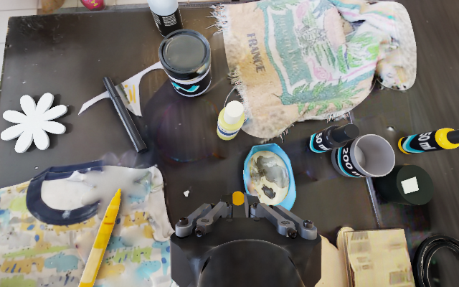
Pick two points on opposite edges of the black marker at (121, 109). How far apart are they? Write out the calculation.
Actual size ≈ 14.4 cm
Edge pixels: (105, 76), (143, 152)
Size in pixels = √((143 - 105)² + (152 - 76)²) = 85 px
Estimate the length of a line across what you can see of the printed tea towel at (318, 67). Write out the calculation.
Actual size ≈ 37.3 cm
Edge pixels: (230, 74), (416, 61)
Size in pixels = √((416 - 230)² + (74 - 61)²) = 186 px
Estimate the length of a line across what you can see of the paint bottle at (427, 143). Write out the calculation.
Actual size ≈ 3.1 cm
Edge pixels: (426, 132), (429, 151)
Size in pixels = √((429 - 426)² + (151 - 132)²) = 19 px
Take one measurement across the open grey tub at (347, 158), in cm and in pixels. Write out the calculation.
Actual size ≈ 6.4 cm
Edge pixels: (363, 135), (363, 177)
Size in pixels = 177 - 135 = 42 px
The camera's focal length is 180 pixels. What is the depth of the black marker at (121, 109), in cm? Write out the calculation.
Distance = focal length · actual size / size in pixels = 180 · 14.4 / 85 = 30.5 cm
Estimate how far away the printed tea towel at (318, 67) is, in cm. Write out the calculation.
Distance = focal length · actual size / size in pixels = 180 · 37.3 / 186 = 36.1 cm
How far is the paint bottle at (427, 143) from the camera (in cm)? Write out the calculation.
Distance = focal length · actual size / size in pixels = 180 · 3.1 / 19 = 29.4 cm
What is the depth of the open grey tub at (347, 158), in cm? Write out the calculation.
Distance = focal length · actual size / size in pixels = 180 · 6.4 / 42 = 27.4 cm
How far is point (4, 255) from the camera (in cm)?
24.5
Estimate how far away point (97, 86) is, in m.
0.307
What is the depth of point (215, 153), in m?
0.298
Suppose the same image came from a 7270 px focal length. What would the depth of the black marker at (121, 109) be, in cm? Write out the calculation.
Distance = focal length · actual size / size in pixels = 7270 · 14.4 / 85 = 1231.6 cm
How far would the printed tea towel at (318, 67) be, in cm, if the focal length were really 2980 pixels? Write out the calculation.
Distance = focal length · actual size / size in pixels = 2980 · 37.3 / 186 = 597.6 cm
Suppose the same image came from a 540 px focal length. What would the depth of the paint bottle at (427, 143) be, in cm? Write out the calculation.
Distance = focal length · actual size / size in pixels = 540 · 3.1 / 19 = 88.1 cm
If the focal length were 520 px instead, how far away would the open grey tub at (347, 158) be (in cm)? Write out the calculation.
Distance = focal length · actual size / size in pixels = 520 · 6.4 / 42 = 79.2 cm
